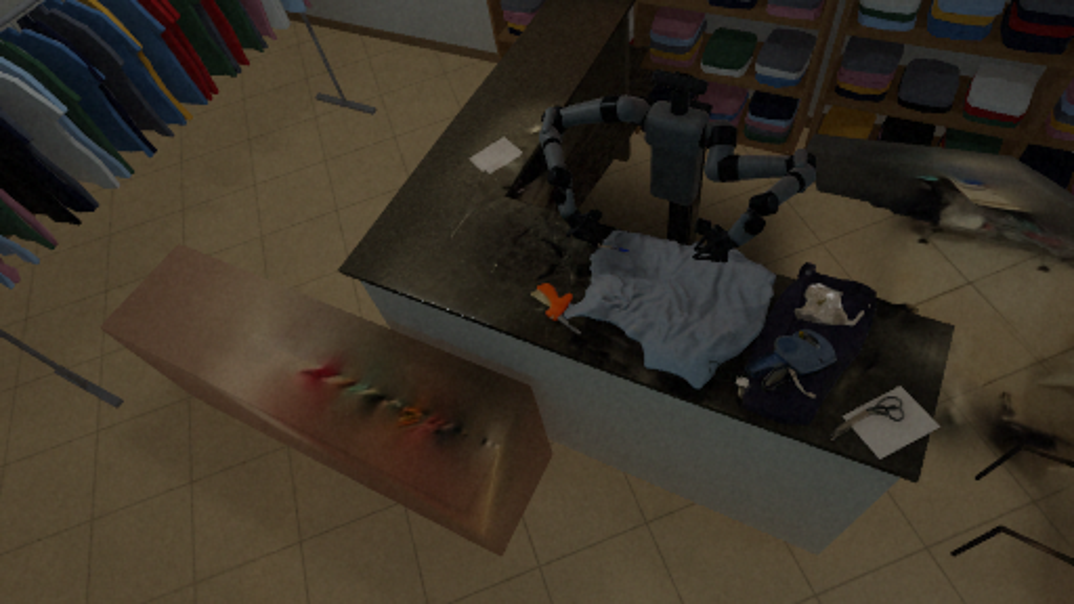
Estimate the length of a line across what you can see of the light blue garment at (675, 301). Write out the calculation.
Actual size ~ 59.1 cm
Edge pixels: (591, 261), (754, 339)
Size in the image = sqrt((754 - 591)**2 + (339 - 261)**2) = 181 px
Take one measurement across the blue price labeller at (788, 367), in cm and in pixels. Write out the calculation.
Actual size ~ 24.1 cm
Edge pixels: (763, 391), (822, 336)
Size in the image = sqrt((822 - 763)**2 + (391 - 336)**2) = 81 px
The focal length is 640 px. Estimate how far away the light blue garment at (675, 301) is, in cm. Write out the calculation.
Depth = focal length * actual size / size in the image = 640 * 59.1 / 181 = 209.0 cm
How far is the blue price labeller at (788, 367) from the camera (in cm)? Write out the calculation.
Depth = focal length * actual size / size in the image = 640 * 24.1 / 81 = 190.4 cm
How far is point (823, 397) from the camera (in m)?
1.772
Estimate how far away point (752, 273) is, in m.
2.055
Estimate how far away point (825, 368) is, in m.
1.792
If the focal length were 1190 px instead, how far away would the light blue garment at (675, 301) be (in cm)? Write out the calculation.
Depth = focal length * actual size / size in the image = 1190 * 59.1 / 181 = 388.6 cm
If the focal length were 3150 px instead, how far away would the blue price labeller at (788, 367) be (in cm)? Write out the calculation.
Depth = focal length * actual size / size in the image = 3150 * 24.1 / 81 = 937.2 cm
